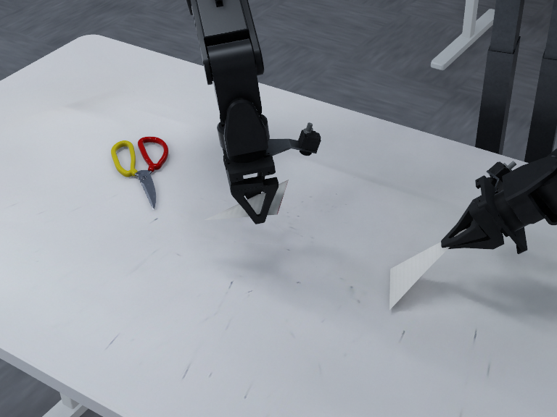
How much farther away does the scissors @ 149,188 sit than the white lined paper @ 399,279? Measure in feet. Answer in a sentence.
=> It's 0.7 feet deeper.
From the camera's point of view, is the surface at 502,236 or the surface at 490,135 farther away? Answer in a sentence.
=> It's the surface at 490,135.
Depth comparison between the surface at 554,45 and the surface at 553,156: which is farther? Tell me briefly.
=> The surface at 554,45, by depth.
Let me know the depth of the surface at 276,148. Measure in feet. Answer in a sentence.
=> I'd say 4.1 feet.
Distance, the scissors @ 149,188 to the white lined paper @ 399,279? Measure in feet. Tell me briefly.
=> ~1.5 feet
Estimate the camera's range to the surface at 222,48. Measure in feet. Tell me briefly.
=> 3.8 feet from the camera.
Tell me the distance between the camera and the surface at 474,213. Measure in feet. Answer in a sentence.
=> Its depth is about 3.9 feet.
